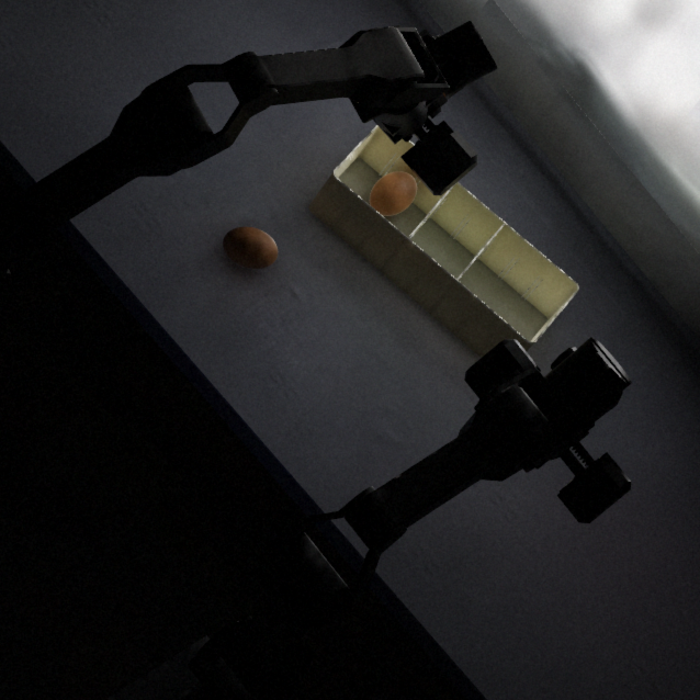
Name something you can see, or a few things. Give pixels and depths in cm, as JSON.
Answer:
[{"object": "brown egg", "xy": [249, 239], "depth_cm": 387.3}]

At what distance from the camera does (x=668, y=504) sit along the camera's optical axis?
13.093 ft

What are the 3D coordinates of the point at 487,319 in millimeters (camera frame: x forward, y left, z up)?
(3943, -148, 32)

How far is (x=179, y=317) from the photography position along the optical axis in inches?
150.79

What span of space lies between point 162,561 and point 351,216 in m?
0.80

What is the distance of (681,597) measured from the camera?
12.884 feet

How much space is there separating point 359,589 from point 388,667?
1.45 metres

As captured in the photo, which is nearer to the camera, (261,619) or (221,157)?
(261,619)

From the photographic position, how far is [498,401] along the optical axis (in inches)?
131.13

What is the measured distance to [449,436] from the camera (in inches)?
153.75

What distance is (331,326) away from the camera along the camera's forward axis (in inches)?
154.16

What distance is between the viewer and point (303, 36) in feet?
13.54

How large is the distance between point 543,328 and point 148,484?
842 mm

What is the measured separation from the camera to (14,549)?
14.812ft

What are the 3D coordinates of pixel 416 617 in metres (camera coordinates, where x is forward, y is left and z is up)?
(3.755, -0.068, -0.272)

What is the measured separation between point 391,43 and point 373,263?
0.39 m

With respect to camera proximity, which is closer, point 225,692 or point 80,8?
point 225,692

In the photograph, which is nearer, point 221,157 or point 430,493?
point 430,493
